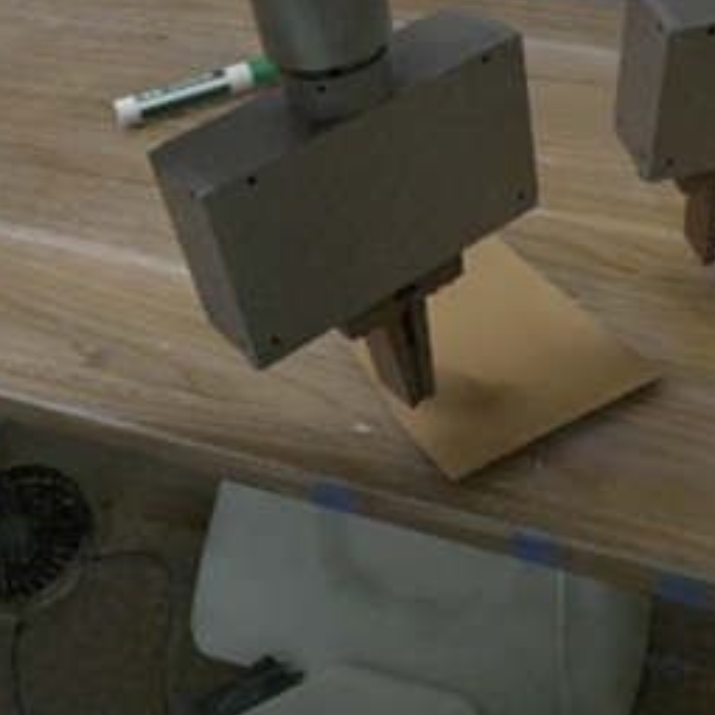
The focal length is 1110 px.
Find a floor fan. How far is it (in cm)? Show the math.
Pixel: (40, 562)
Opposite edges: (15, 466), (15, 622)
Size in pixels = 622 - 466 = 156 px
Physical size ≈ 21.0 cm
Depth = focal length * physical size / size in pixels = 1110 * 21.0 / 156 = 149.4 cm
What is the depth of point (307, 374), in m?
0.583
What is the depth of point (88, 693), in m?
1.381
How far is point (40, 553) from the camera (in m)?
1.424
